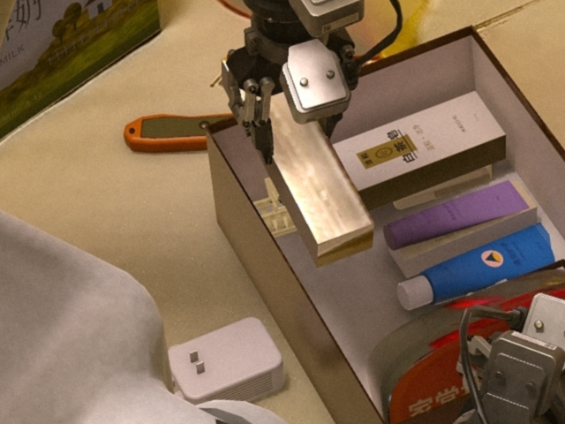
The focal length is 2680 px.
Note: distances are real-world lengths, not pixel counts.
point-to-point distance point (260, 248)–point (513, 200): 0.2 metres
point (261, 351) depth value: 2.1 metres
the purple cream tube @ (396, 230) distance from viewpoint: 2.2 metres
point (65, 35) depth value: 2.3 metres
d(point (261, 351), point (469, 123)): 0.3 metres
